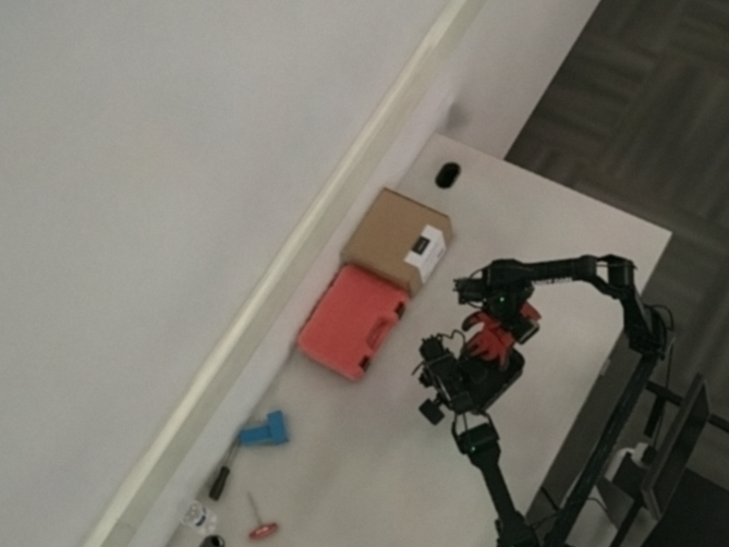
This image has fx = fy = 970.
To pick up the brown cardboard box near x=412, y=234, how wide is it across? Answer: 0.25 m.
Is the red tool case near x=368, y=298 small enough across to fit a 0.51 m opening? Answer: Yes.
How far does the red tool case near x=368, y=298 extend at its longest? Answer: 0.29 m.
how far away is the brown cardboard box near x=412, y=234 from the camera in this shot Answer: 2.73 m.
